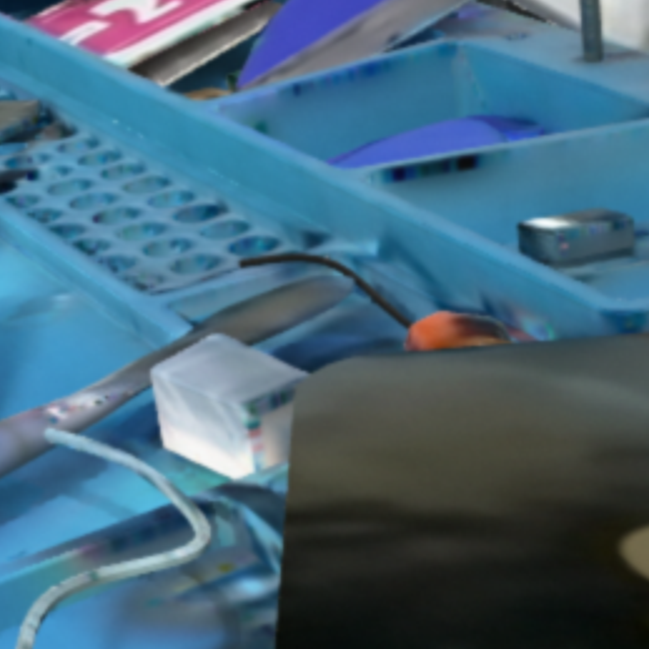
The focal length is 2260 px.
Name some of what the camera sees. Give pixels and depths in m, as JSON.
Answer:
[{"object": "small white block", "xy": [219, 392], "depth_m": 0.187}]

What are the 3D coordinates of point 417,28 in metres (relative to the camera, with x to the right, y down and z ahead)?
(0.011, -0.036, 0.276)

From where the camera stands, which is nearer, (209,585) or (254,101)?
(209,585)

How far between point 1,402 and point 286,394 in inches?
1.52

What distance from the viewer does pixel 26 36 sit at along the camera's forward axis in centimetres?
30.5

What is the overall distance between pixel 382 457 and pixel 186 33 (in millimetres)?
142

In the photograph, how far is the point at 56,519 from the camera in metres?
0.189

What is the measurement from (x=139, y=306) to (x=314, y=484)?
6.3 cm

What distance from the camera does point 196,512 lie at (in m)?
0.171

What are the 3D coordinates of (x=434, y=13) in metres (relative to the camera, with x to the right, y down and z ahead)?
(0.013, -0.037, 0.276)

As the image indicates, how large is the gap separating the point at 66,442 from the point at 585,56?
0.095 metres

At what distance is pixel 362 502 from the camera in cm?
16.2

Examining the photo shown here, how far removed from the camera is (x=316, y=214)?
0.238m

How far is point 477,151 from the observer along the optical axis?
0.236 metres

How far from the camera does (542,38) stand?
271mm

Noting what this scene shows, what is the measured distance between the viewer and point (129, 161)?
0.276 meters
